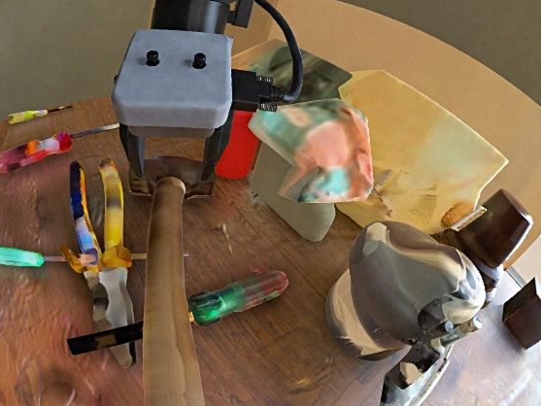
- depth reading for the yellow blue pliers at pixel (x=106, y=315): 0.143 m
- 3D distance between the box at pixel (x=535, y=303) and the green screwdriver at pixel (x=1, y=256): 0.585 m
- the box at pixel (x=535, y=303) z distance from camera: 0.212 m
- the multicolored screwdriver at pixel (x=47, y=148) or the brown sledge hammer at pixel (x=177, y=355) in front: the brown sledge hammer
